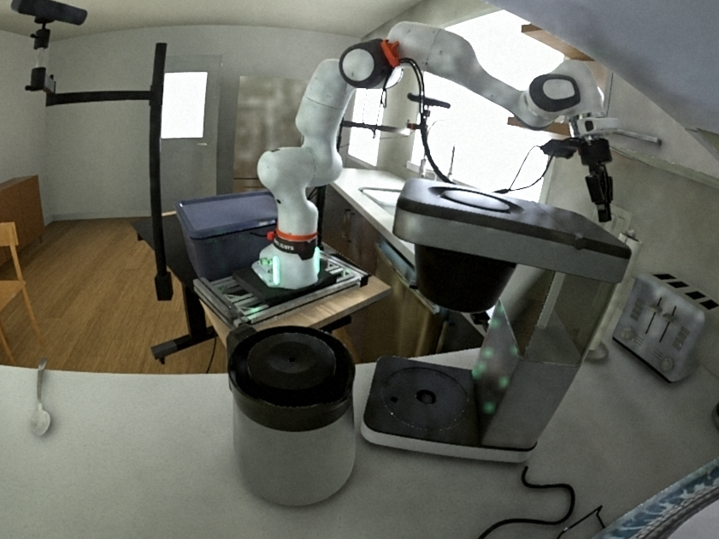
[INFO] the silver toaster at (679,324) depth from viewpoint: 559 millimetres.
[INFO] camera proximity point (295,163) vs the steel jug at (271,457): The steel jug at (271,457).
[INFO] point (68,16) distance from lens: 318 millimetres.
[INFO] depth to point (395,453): 438 millimetres.
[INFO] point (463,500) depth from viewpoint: 366 millimetres.
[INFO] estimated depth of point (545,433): 476 millimetres.
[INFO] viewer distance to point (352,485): 383 millimetres.
